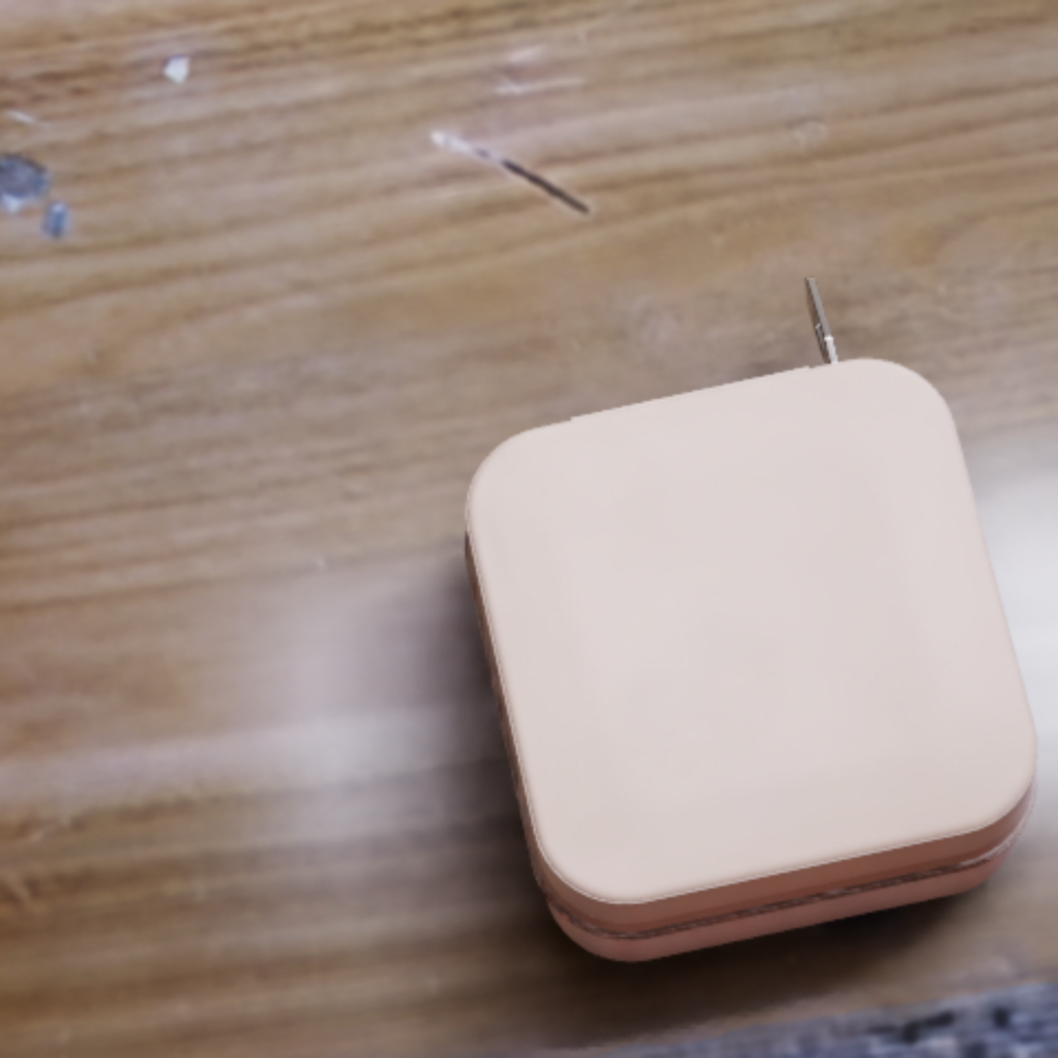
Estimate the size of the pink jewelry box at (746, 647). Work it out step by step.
Real size ≈ 10.6 cm
Endpoints: (683, 394), (815, 923)
Apparent size = √((815 − 683)² + (923 − 394)²) = 545 px
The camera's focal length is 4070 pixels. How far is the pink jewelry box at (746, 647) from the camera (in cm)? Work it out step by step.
Distance = focal length × real size ÷ apparent size = 4070 × 10.6 ÷ 545 = 79.2 cm
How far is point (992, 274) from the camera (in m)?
0.851
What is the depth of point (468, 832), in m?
0.822
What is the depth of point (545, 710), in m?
0.775
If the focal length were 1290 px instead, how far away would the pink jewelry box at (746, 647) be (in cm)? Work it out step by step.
Distance = focal length × real size ÷ apparent size = 1290 × 10.6 ÷ 545 = 25.1 cm
